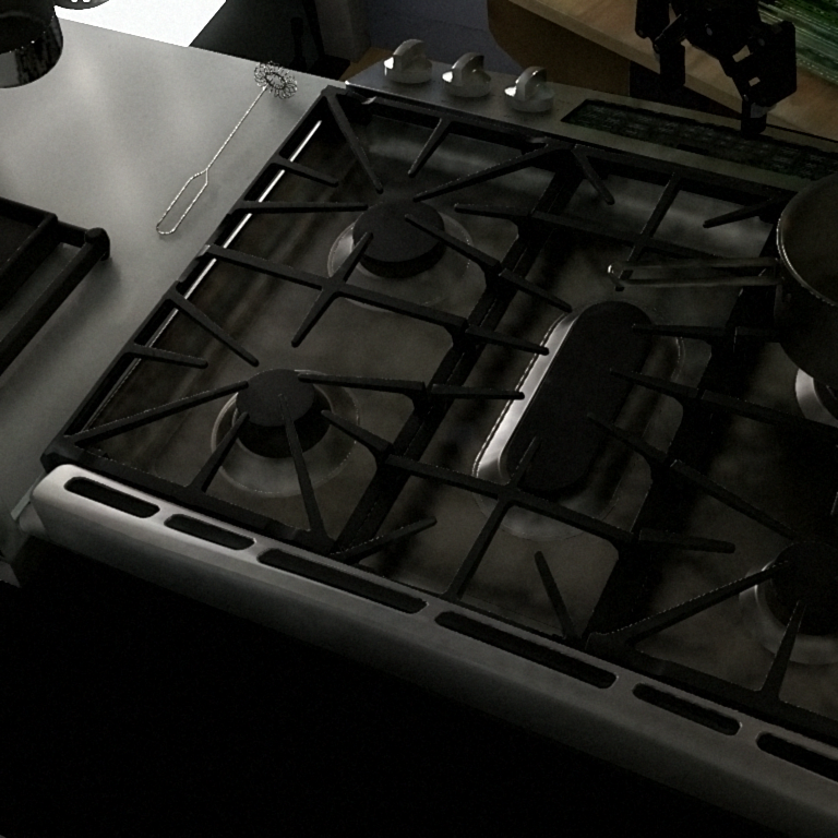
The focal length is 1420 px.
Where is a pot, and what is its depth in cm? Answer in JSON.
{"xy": [811, 248], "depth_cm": 120.2}
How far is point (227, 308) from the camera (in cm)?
136.3
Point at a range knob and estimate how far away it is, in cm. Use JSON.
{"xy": [541, 97], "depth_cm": 143.8}
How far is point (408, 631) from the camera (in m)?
1.02
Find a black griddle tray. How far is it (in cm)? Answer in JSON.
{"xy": [30, 229], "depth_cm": 140.2}
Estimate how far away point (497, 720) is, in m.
1.05
